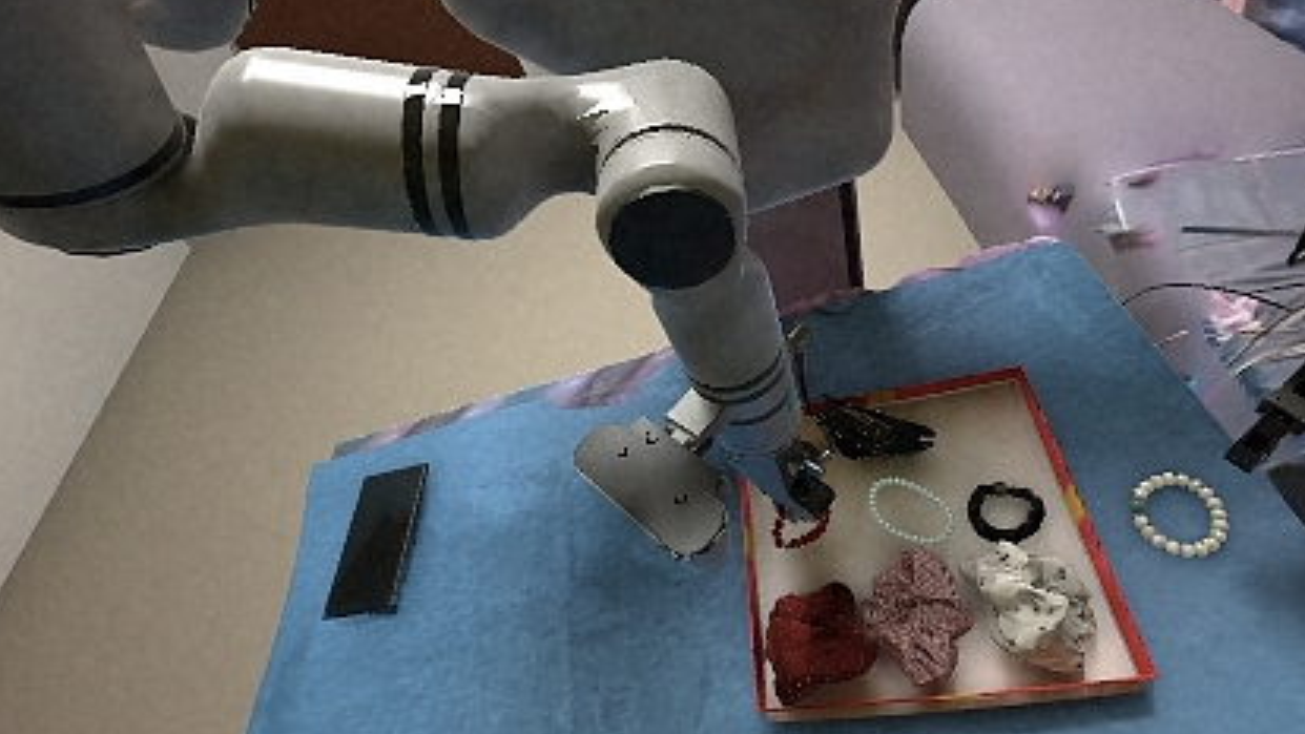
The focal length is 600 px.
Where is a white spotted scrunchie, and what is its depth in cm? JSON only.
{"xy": [1041, 634], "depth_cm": 40.4}
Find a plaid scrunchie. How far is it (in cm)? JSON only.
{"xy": [909, 634], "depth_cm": 44.4}
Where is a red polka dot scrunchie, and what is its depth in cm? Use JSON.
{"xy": [802, 631], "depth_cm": 44.8}
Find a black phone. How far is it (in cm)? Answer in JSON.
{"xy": [373, 530], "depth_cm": 64.8}
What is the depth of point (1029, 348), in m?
0.593
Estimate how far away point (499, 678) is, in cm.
54.3
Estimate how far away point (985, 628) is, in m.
0.463
